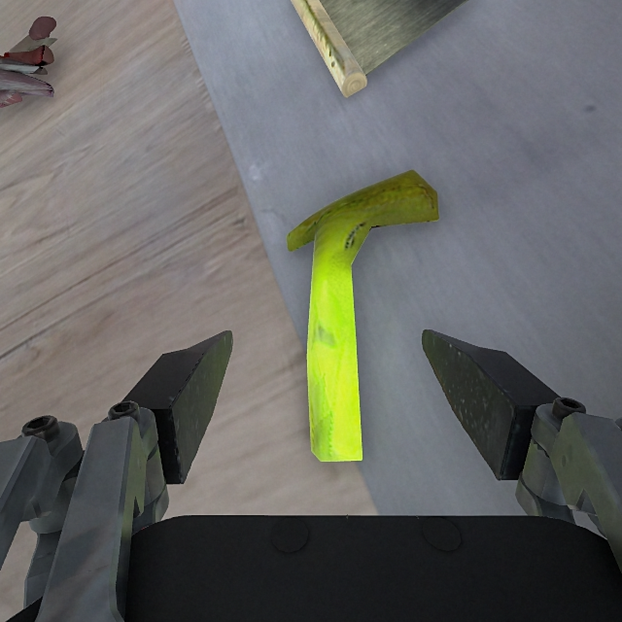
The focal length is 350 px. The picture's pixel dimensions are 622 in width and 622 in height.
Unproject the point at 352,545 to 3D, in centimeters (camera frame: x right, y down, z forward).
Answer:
(0.5, 2.9, 4.3)

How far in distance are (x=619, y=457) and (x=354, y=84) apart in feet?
0.787

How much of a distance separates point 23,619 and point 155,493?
34 millimetres

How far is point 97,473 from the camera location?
0.149 feet

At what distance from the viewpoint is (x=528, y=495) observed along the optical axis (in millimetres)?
72

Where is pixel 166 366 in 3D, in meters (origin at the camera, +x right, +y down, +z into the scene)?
(-0.037, 0.014, 0.090)

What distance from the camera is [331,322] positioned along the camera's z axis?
164 mm

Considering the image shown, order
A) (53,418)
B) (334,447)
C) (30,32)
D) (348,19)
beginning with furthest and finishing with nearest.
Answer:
(30,32)
(348,19)
(334,447)
(53,418)

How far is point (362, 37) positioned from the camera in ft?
0.763

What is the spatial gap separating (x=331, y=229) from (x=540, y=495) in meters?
0.136

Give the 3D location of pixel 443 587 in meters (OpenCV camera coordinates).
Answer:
(0.015, 0.031, 0.039)

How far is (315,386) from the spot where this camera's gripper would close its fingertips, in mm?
36

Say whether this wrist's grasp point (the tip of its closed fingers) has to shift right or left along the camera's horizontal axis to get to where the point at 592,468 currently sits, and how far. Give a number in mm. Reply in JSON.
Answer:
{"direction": "right", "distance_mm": 33}

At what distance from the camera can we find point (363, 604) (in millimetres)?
37

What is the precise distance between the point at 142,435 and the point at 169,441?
0.013m

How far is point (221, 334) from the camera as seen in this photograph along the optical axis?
122 mm

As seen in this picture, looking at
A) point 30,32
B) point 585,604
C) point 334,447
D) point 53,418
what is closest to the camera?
point 585,604

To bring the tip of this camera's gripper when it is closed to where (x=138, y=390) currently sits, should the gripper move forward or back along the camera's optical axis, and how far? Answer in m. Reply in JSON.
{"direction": "back", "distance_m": 0.057}

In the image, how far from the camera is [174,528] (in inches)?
1.76

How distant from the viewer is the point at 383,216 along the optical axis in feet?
0.582

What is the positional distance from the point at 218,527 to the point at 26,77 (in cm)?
51.7

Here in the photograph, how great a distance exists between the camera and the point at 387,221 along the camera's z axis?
7.02 inches

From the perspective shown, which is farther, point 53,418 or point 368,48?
point 368,48

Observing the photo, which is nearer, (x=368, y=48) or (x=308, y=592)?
(x=308, y=592)

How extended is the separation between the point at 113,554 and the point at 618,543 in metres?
0.056

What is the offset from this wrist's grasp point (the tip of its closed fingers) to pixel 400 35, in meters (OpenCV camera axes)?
(0.050, -0.183, 0.084)

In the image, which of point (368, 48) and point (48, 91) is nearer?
point (368, 48)
